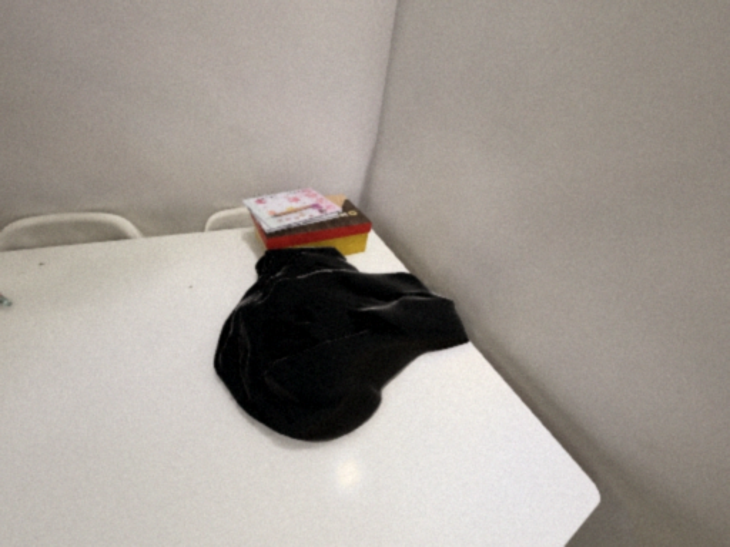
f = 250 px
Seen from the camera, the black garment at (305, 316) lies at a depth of 433 mm.
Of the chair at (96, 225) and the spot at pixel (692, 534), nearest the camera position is the spot at pixel (692, 534).
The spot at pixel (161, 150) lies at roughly 628 mm from the camera.
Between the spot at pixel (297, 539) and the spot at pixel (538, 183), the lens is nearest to the spot at pixel (297, 539).
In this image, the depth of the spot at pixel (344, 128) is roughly 780 mm.
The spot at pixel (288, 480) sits 334 mm from the camera.
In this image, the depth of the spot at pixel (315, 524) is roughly 307 mm.
